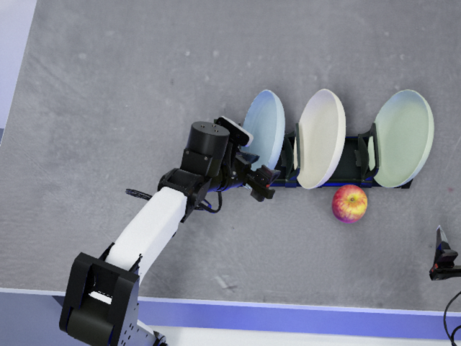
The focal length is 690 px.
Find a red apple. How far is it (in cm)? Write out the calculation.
Location: (353, 198)
Opposite edges: (340, 221), (357, 186)
Size in pixels = √((357 − 340)² + (221 − 186)²) = 39 px
Actual size ≈ 7.5 cm
Depth = focal length × actual size ÷ size in pixels = 690 × 7.5 ÷ 39 = 132.7 cm
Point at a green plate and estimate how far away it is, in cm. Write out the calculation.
Location: (408, 136)
Opposite edges: (404, 90), (404, 184)
Size in pixels = 184 − 90 = 94 px
Actual size ≈ 18.7 cm
Depth = focal length × actual size ÷ size in pixels = 690 × 18.7 ÷ 94 = 137.3 cm
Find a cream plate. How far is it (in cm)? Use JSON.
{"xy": [329, 132], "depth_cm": 133.9}
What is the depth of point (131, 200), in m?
1.410
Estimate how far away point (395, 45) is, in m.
1.553
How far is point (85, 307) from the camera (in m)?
0.888
